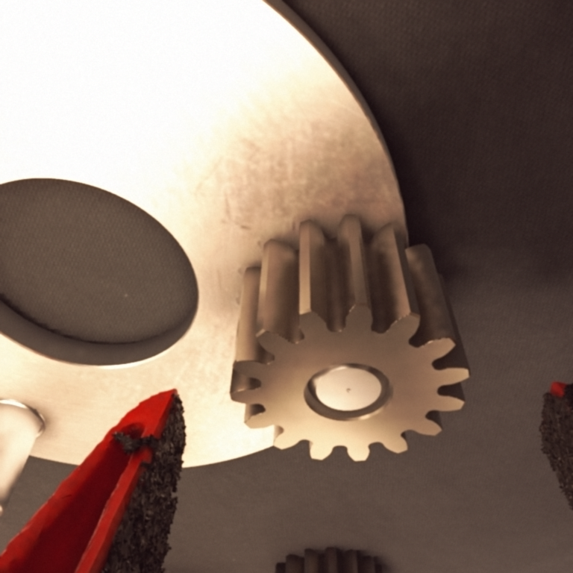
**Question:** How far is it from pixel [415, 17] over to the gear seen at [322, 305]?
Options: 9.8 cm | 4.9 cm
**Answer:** 4.9 cm

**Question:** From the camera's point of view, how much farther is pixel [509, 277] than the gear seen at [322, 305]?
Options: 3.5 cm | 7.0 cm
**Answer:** 3.5 cm

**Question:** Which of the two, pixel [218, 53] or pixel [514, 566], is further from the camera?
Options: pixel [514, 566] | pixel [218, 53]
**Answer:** pixel [514, 566]

